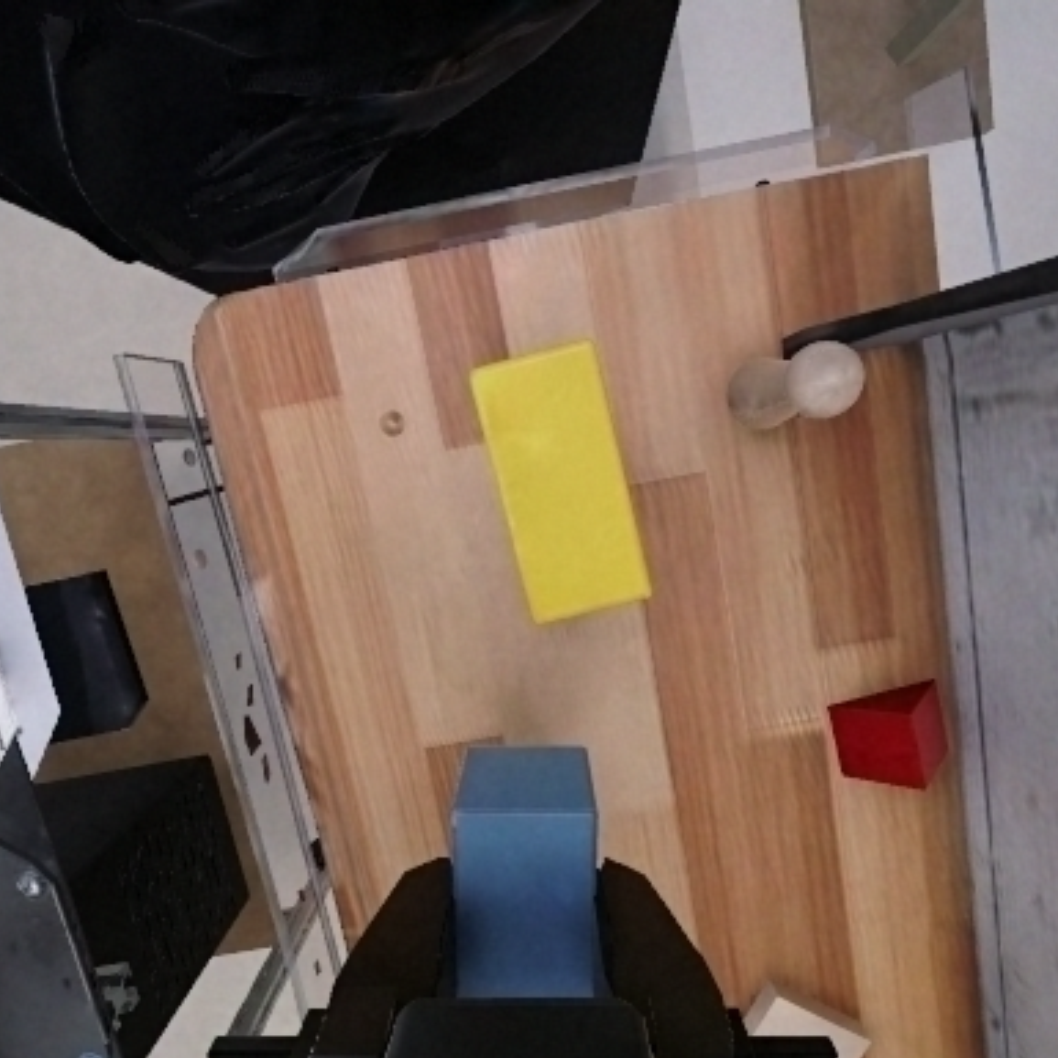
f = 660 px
Q: Jaw opening for the yellow block near (559, 435)?
A: Roughly 28mm.
Q: Tell me: the red block near (897, 737) or the bare wooden pawn near (825, 364), which is nearer the camera?
A: The bare wooden pawn.
Q: I'm about to grab the red block near (897, 737). How wide is it?
A: Roughly 38mm.
